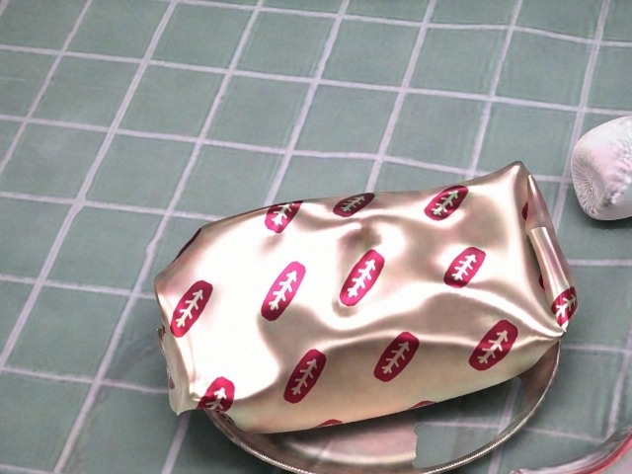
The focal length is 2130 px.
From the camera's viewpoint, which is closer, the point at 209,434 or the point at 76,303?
the point at 209,434

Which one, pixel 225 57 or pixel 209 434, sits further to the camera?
pixel 225 57

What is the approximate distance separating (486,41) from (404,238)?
198mm

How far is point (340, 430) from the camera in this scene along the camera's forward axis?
77.3cm

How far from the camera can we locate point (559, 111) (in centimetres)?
90.1

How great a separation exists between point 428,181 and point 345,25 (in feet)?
0.37

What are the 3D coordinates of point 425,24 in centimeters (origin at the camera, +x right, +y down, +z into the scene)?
(4.9, -9.5, 95.1)

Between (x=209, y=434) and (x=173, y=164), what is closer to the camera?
(x=209, y=434)

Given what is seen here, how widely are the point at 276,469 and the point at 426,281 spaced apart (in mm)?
86

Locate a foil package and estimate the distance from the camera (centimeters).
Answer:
[275,347], 74.6 centimeters

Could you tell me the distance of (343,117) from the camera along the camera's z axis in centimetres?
90.6

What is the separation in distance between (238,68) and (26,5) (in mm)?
113

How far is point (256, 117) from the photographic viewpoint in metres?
0.91

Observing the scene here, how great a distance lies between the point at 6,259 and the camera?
33.51 inches

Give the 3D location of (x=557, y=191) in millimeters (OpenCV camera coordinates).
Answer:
(98, -19, 863)

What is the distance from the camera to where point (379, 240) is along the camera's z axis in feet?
2.50

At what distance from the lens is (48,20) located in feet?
3.18

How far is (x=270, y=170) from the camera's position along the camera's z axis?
0.88 m
